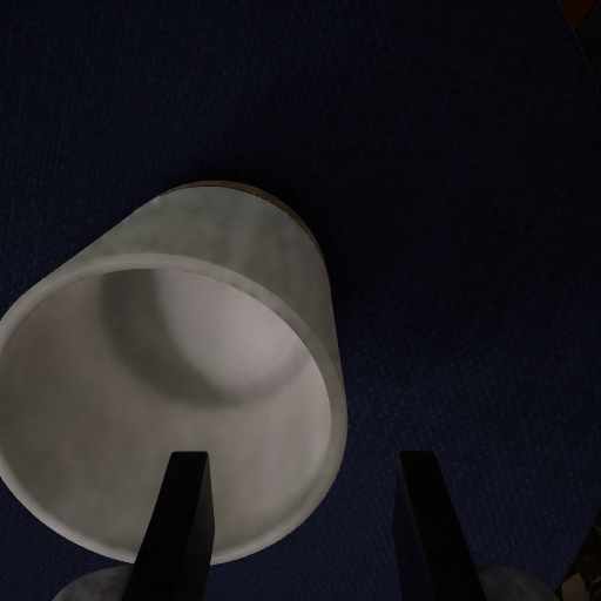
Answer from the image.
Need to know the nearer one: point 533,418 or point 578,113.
point 578,113
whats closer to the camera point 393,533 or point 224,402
point 393,533
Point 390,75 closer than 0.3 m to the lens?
yes
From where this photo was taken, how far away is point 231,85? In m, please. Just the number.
0.214
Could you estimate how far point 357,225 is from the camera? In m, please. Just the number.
0.233
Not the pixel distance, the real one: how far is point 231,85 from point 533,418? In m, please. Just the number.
0.198
